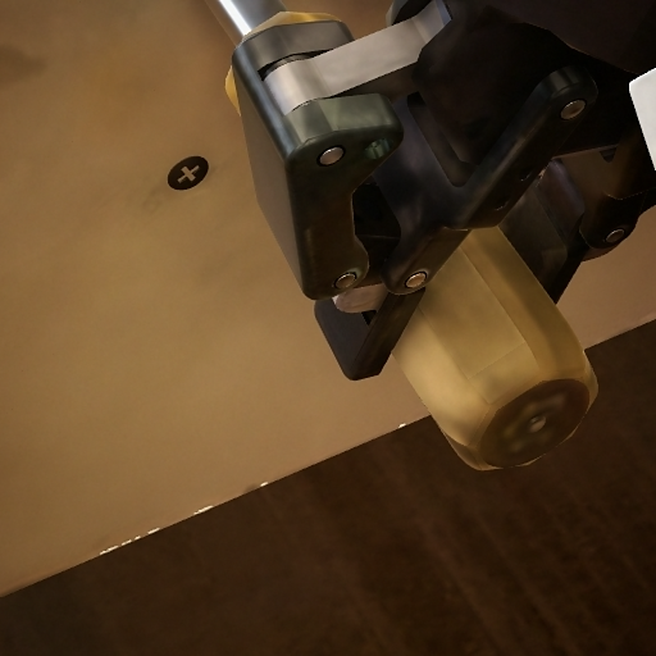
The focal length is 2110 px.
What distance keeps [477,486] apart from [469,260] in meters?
0.987

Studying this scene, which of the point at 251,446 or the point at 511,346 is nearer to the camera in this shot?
the point at 511,346

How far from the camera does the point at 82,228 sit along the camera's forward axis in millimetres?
608

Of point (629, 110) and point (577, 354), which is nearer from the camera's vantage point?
point (629, 110)

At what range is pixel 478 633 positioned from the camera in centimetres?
135.6

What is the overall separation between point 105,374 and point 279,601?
2.404 feet

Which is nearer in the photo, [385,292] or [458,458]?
[385,292]

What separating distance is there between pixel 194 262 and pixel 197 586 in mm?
767

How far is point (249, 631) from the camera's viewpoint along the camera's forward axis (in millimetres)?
1362

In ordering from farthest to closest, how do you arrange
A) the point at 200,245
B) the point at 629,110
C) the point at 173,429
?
the point at 173,429 > the point at 200,245 > the point at 629,110

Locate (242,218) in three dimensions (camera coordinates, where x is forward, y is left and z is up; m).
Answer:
(0.638, 0.026, 0.033)

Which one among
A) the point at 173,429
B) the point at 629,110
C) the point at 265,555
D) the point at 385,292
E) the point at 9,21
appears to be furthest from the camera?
the point at 265,555

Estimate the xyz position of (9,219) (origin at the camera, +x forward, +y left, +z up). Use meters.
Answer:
(0.591, 0.089, 0.030)

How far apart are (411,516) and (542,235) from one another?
0.962 meters

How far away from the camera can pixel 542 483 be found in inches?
56.16

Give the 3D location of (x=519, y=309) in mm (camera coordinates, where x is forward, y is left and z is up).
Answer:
(444, -40, 4)

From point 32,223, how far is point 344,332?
16.5 cm

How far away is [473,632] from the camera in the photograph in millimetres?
1356

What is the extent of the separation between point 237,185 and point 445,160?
22.0cm

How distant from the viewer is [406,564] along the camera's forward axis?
1.390m

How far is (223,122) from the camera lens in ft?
1.978

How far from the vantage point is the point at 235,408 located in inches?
27.84

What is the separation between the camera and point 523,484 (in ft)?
4.679
